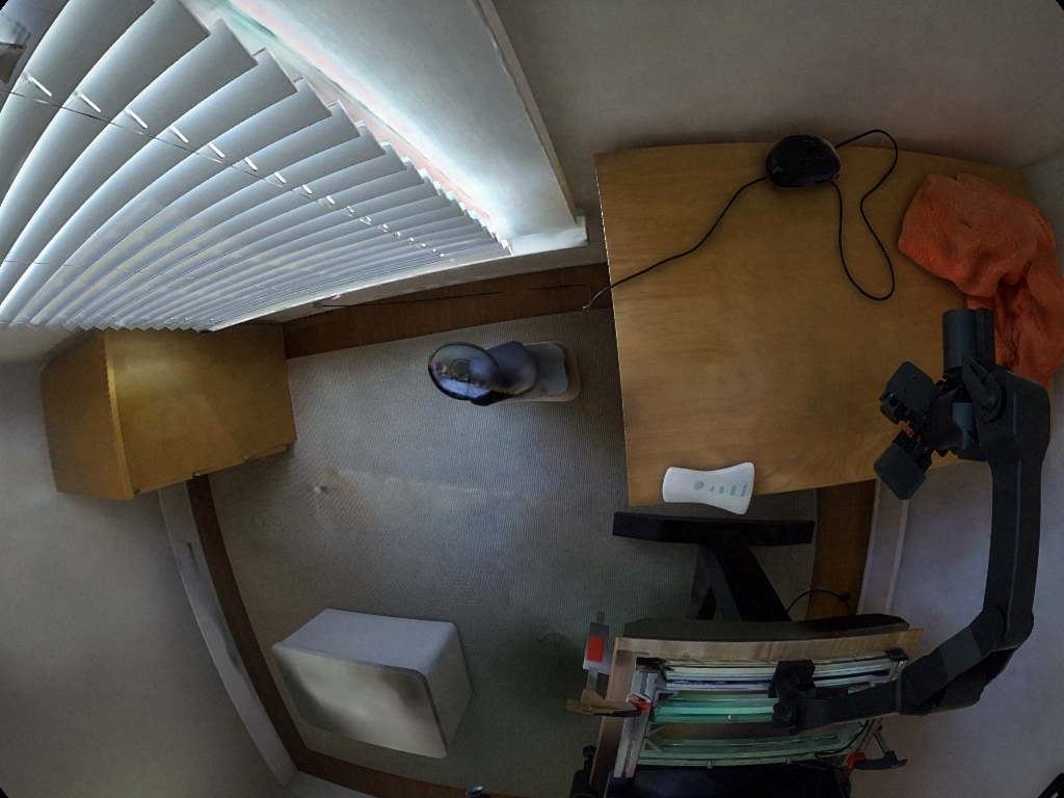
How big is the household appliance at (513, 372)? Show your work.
Actual size: about 39.2 cm
Opposite edges: (430, 375), (577, 370)
Size in the image = sqrt((577 - 430)^2 + (375 - 370)^2) = 147 px
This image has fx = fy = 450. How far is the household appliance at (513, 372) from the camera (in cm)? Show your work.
Distance from the camera = focal length * actual size / size in the image = 450 * 39.2 / 147 = 120.0 cm
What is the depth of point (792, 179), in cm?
46.2
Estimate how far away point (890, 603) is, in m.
1.028
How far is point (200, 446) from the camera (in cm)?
111.7
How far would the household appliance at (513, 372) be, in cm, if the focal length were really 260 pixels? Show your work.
Distance from the camera = focal length * actual size / size in the image = 260 * 39.2 / 147 = 69.3 cm
